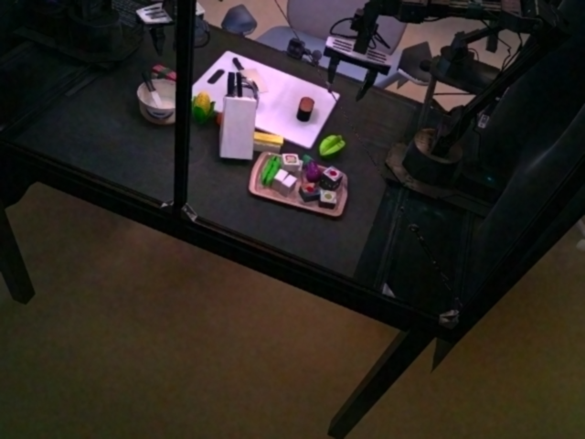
[request] Would the yellow toy corn cob at x=199, y=119 be more than 220 cm from the camera in this shot?
[1] Yes
[2] No
[reply] 2
[request] How far back from the lens is the surface at x=255, y=252?
[1] 99.1 cm
[2] 48.3 cm
[reply] 1
[request] Work out how far the yellow block at x=262, y=138 is from the yellow toy corn cob at x=199, y=119.
[1] 11.6 cm
[2] 8.0 cm
[3] 16.7 cm
[reply] 3
[request] The surface at x=26, y=29 and the white knife holder at x=239, y=125: which of them is farther from the lens?
[1] the surface at x=26, y=29
[2] the white knife holder at x=239, y=125
[reply] 1
[request] Can you tell how far the yellow block at x=262, y=138 is from the camera?
[1] 390.7 cm
[2] 117.4 cm
[3] 214.2 cm
[reply] 2
